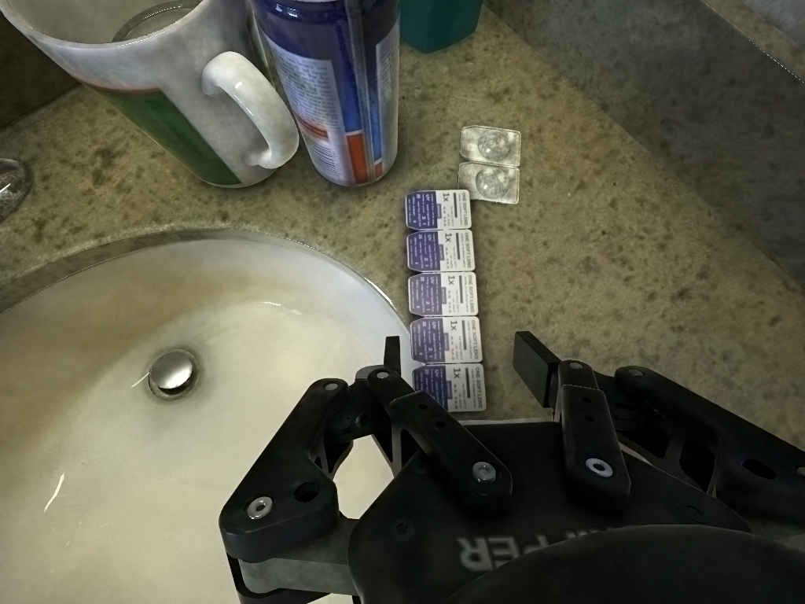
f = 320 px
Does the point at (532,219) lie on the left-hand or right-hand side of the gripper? right
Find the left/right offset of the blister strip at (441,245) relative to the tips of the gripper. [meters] left by 0.001m
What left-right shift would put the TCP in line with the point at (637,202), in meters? right by 0.146m
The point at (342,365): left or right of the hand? left
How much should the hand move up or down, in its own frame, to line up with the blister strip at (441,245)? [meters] up by 0.048m
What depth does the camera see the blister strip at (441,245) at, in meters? ~0.210m
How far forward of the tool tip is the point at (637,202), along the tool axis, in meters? ~0.081m
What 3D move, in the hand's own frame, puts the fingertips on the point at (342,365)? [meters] left by 0.085m / down by 0.079m / forward by 0.129m
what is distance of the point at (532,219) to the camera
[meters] ~0.225m
